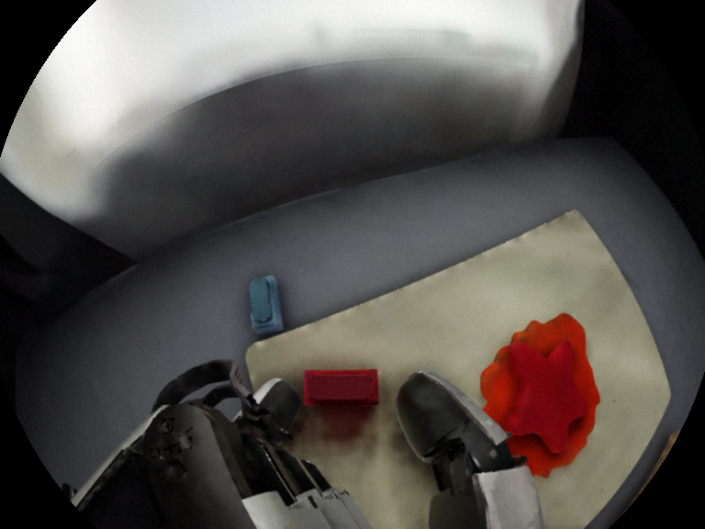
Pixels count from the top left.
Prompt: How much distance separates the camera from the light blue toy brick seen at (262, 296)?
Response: 13.6 cm

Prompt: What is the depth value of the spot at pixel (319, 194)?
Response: 19.4 cm

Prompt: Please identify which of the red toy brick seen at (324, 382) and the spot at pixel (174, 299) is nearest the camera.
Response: the red toy brick seen at (324, 382)

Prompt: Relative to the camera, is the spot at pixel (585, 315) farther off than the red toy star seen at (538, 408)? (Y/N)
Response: Y

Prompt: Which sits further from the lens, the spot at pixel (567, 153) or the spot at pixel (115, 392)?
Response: the spot at pixel (567, 153)

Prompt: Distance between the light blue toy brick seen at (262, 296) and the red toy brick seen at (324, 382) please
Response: 6.4 cm

